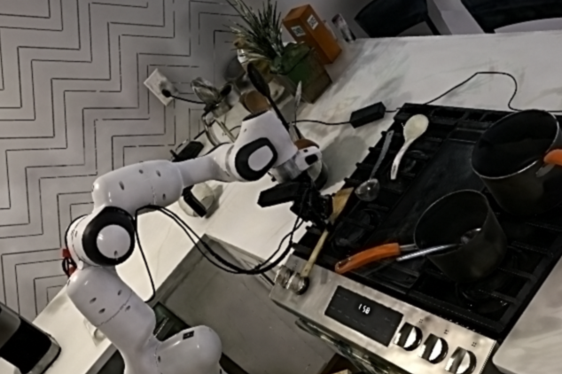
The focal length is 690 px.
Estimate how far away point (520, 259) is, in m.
1.44
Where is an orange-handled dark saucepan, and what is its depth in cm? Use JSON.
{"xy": [488, 245], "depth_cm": 135.9}
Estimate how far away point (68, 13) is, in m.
2.49
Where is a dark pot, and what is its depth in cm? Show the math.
Location: (546, 168)
Endpoints: (491, 194), (561, 132)
Apparent span = √((561 - 491)² + (194 - 132)²) = 94 px
Actual span ≈ 18.0 cm
Depth = focal length × actual span / apparent span = 690 × 18.0 / 94 = 132.1 cm
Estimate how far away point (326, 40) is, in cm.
252.4
